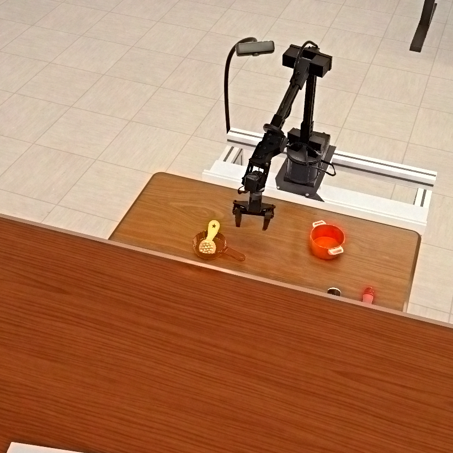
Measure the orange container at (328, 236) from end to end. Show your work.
Real size: about 8.4 cm
Opposite edges: (310, 237), (344, 242)
Size in the image = sqrt((344 - 310)^2 + (242 - 237)^2) = 34 px
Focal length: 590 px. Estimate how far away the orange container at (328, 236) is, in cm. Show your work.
Depth = focal length * real size / size in the image = 590 * 8.4 / 34 = 145.8 cm
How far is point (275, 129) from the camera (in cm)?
130.3
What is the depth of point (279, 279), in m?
1.42
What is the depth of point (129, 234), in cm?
150.0
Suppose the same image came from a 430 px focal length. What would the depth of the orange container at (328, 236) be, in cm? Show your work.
Depth = focal length * real size / size in the image = 430 * 8.4 / 34 = 106.2 cm
